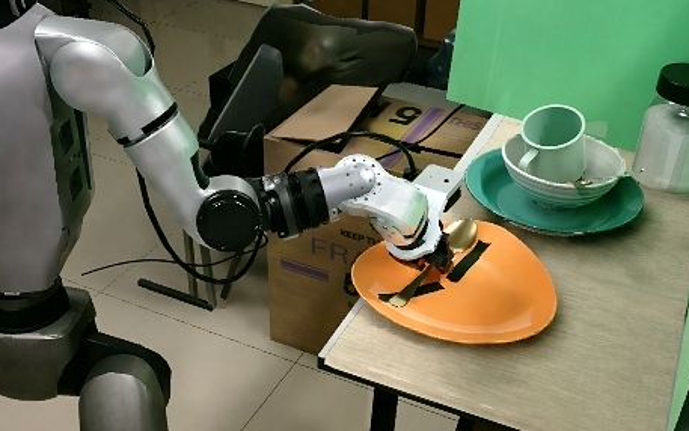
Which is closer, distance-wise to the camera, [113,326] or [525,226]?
[525,226]

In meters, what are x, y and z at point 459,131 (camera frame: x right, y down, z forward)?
(0.250, -0.182, 1.747)

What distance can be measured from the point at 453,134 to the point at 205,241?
1.028 m

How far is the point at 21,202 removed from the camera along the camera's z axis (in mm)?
782

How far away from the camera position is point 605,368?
86.0cm

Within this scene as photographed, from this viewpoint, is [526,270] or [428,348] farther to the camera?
[526,270]

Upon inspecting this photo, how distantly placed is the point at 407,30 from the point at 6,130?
1577 millimetres

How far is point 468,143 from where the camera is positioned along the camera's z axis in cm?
170.0

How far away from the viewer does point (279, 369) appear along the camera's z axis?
1.915 metres

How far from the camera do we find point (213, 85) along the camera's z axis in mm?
2519

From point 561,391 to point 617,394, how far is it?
5.8 centimetres

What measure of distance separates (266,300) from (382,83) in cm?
65.5

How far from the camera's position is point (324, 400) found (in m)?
1.835

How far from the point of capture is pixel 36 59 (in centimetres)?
72.4

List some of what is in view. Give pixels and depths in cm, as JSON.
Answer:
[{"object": "orange plate", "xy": [474, 302], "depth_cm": 94.1}, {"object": "light green mug", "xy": [545, 133], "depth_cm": 115.6}]

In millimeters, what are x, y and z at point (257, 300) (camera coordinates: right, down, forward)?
(-232, 226, 2135)

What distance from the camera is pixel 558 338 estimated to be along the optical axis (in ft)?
2.953

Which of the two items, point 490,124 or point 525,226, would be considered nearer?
point 525,226
